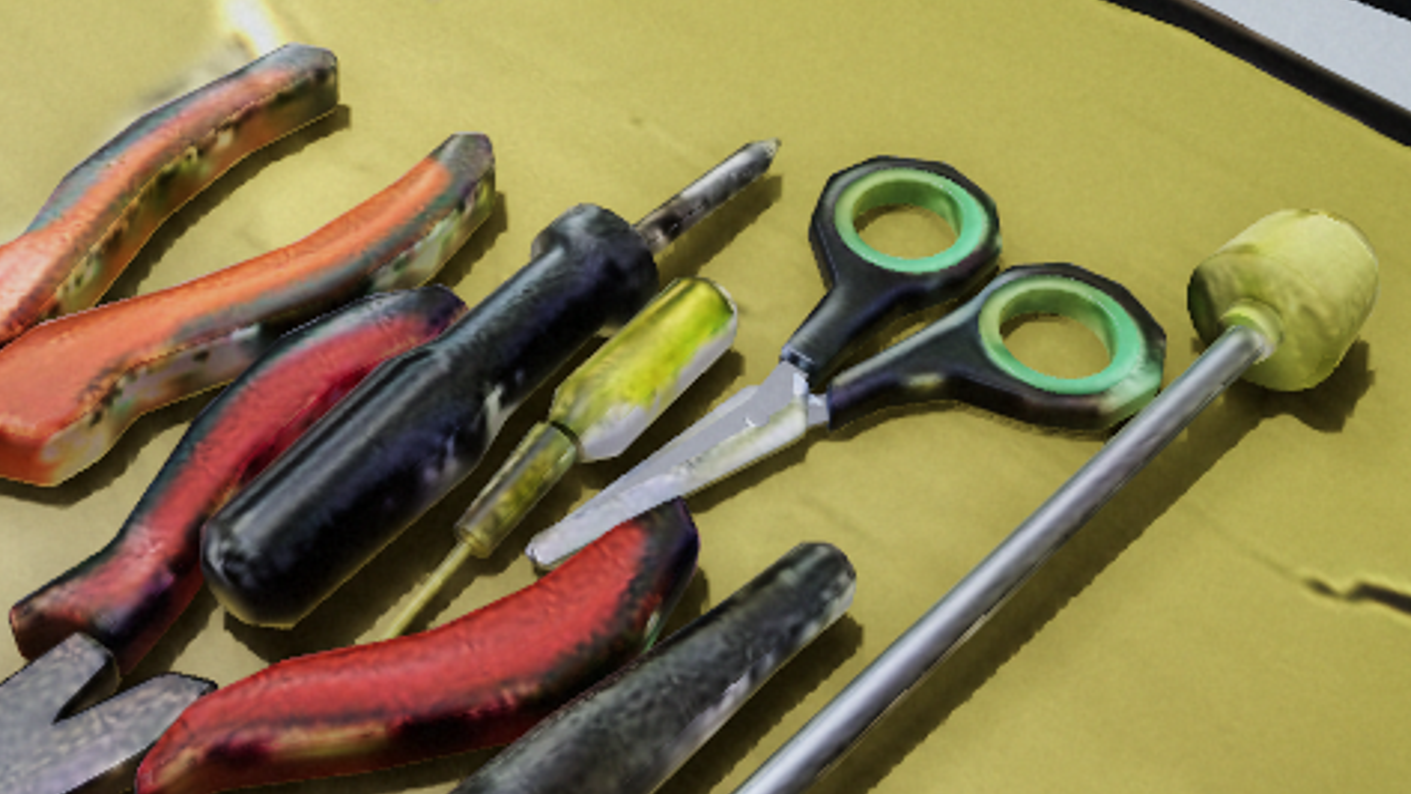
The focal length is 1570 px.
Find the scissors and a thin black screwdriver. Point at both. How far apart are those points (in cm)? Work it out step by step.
Scissors: at (953, 344), depth ≈ 27.8 cm
Thin black screwdriver: at (699, 679), depth ≈ 21.5 cm
Gap across the image ≈ 6.1 cm
Depth gap = 27.8 − 21.5 = 6.3 cm
Straight-line distance = √(gap across the image² + depth gap²) = √(6.1² + 6.3²) = 8.8 cm
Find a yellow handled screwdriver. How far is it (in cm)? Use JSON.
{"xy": [687, 305], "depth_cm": 26.9}
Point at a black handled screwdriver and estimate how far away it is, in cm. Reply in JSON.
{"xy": [359, 440], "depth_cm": 23.3}
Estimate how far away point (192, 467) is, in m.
0.239
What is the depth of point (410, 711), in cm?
21.2
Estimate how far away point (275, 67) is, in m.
0.311
